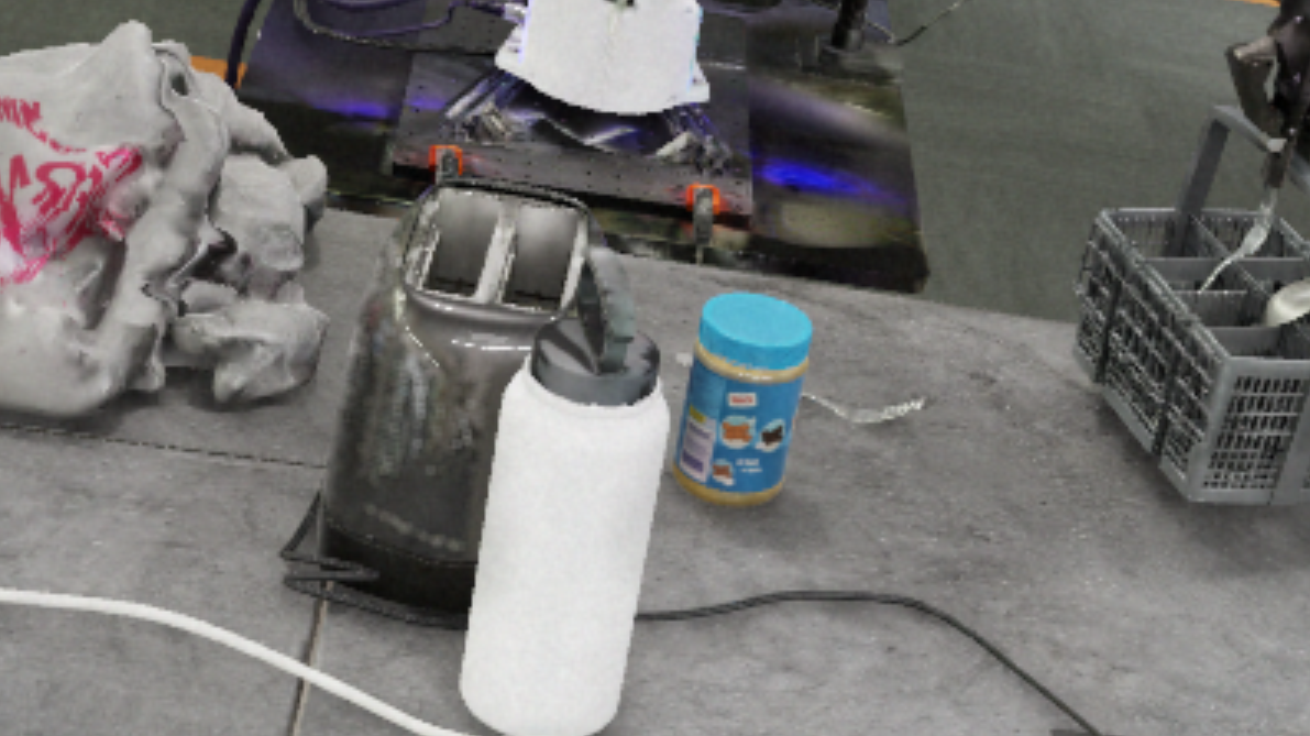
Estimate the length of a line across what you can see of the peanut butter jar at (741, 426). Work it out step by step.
Actual span: about 7.4 cm
Edge pixels: (680, 415), (791, 436)
Apparent span = sqrt((791 - 680)^2 + (436 - 415)^2) = 113 px
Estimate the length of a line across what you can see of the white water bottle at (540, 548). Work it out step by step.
Actual span: about 9.0 cm
Edge pixels: (481, 538), (643, 567)
Apparent span = sqrt((643 - 481)^2 + (567 - 538)^2) = 165 px
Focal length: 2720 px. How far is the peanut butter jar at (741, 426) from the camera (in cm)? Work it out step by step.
Depth = focal length * actual span / apparent span = 2720 * 7.4 / 113 = 178.1 cm
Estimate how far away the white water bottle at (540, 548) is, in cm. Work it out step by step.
Depth = focal length * actual span / apparent span = 2720 * 9.0 / 165 = 148.4 cm
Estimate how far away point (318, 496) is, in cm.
169.6
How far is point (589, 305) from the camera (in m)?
1.471
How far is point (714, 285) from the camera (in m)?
2.068
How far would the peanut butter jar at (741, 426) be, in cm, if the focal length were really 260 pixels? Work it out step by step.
Depth = focal length * actual span / apparent span = 260 * 7.4 / 113 = 17.0 cm
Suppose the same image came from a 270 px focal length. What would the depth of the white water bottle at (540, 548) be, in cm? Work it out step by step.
Depth = focal length * actual span / apparent span = 270 * 9.0 / 165 = 14.7 cm
